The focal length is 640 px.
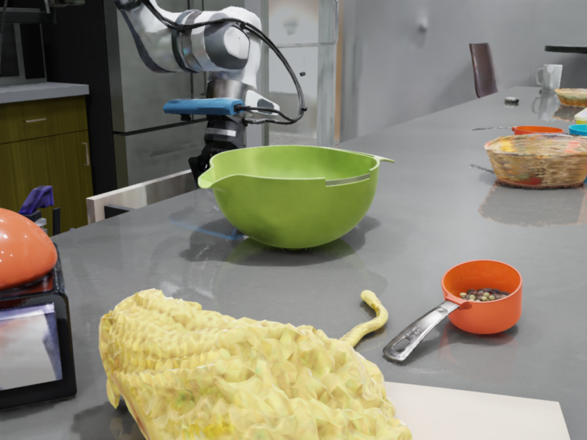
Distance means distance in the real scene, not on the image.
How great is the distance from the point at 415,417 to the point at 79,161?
2.611m

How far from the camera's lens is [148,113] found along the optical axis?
9.266ft

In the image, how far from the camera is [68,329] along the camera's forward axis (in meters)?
0.401

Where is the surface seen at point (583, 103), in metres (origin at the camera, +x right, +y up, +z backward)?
(0.910, 0.364, -2.014)

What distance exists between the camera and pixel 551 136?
1124mm

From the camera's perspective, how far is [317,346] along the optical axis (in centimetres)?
33.2

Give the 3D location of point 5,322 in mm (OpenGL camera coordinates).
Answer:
(-170, -60, -380)

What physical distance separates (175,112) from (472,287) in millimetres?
681

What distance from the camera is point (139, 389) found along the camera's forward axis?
1.099ft

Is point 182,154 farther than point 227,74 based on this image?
Yes

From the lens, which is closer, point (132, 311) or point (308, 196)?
point (132, 311)

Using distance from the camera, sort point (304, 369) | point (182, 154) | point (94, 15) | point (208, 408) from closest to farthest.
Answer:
point (208, 408)
point (304, 369)
point (94, 15)
point (182, 154)

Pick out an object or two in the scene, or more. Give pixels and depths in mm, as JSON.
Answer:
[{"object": "orange-red measuring cup", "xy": [475, 314], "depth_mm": 491}, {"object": "white mug", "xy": [551, 83], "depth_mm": 2449}, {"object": "brown wicker basket", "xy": [536, 162], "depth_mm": 952}, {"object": "lime green bowl", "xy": [267, 179], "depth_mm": 627}]

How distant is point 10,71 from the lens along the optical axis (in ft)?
8.467

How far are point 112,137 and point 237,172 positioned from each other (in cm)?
213.2

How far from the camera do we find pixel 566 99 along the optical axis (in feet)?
6.698

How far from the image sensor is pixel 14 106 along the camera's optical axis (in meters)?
2.462

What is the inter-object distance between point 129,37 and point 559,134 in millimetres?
2011
